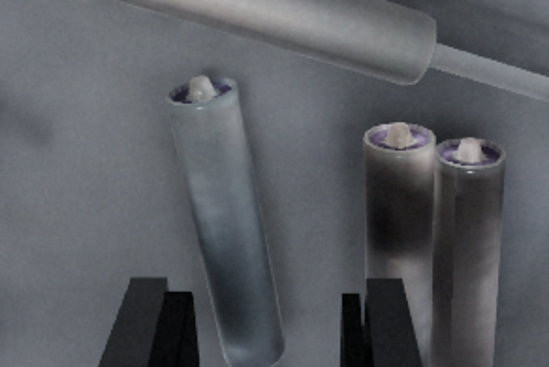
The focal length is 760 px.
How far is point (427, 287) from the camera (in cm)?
11.9
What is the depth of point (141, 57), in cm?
11.3
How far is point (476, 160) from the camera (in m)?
0.112
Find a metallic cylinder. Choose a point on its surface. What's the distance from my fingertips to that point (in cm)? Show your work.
Where the fingertips would meet: pixel (267, 326), depth ≈ 8.9 cm
Metallic cylinder: pixel (245, 349), depth ≈ 12.1 cm
Ahead = object depth − fingertip depth = 12.1 − 8.9 = 3.2 cm
Right of the fingertips ≈ -0.5 cm
Down from the fingertips ≈ 1.3 cm
Distance = √(ahead² + right² + down²) = √(3.2² + (-0.5)² + 1.3²) = 3.5 cm
